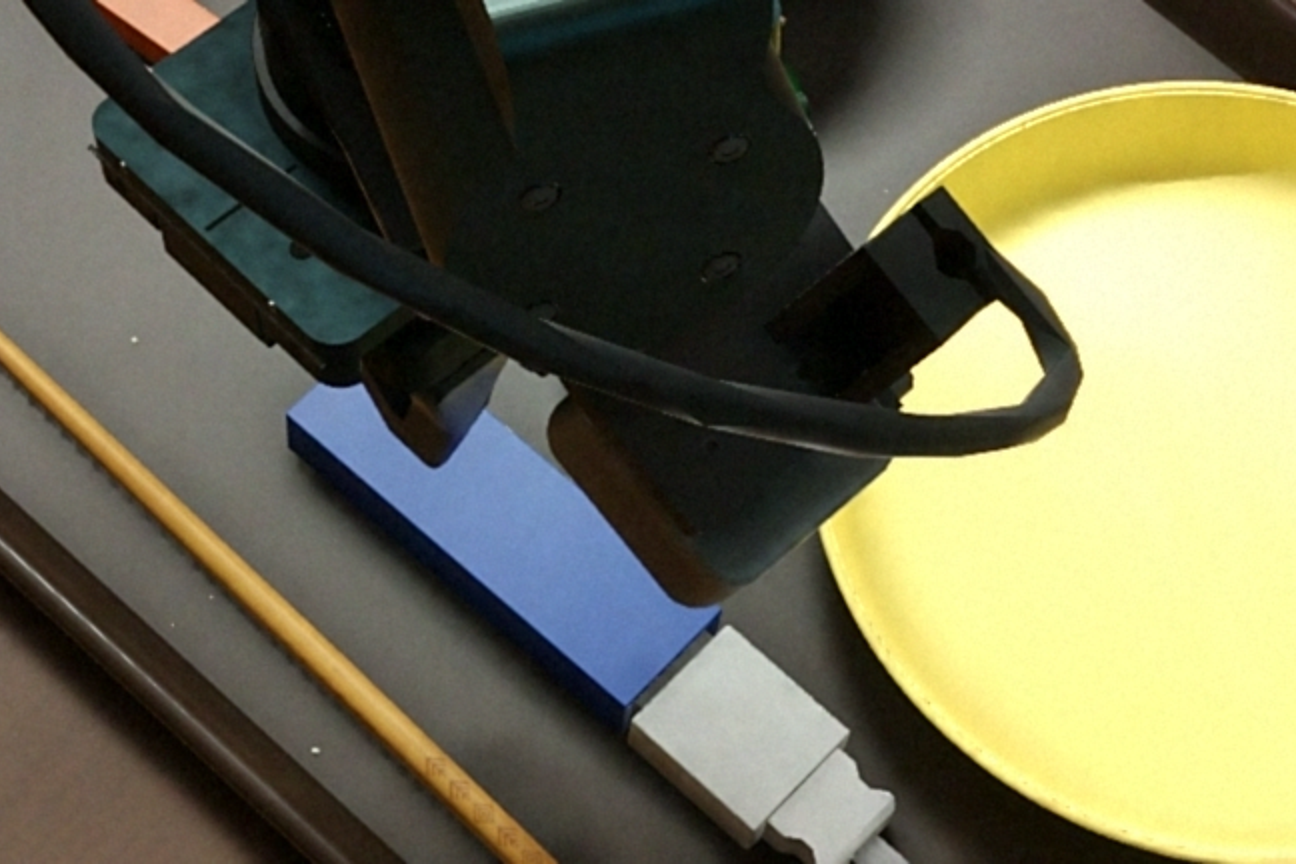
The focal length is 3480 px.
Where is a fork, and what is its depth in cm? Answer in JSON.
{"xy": [743, 767], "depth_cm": 70.3}
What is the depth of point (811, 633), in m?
0.731
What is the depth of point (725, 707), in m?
0.708
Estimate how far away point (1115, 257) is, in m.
0.772
